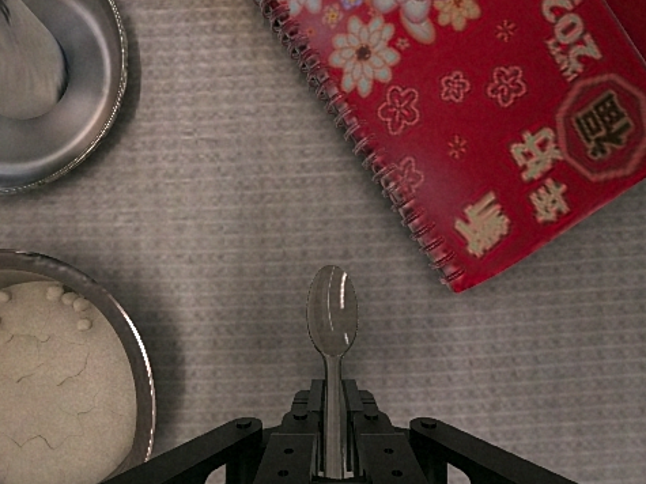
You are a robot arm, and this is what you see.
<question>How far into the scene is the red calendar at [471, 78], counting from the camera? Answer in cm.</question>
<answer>17.3cm</answer>
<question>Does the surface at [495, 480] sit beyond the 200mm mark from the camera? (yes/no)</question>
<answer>no</answer>
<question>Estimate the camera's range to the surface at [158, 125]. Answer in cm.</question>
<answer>19.1cm</answer>
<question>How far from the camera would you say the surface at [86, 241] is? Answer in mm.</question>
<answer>186mm</answer>
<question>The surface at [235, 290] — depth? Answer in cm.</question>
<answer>18.2cm</answer>
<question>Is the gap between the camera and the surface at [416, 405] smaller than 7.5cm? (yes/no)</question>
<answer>no</answer>
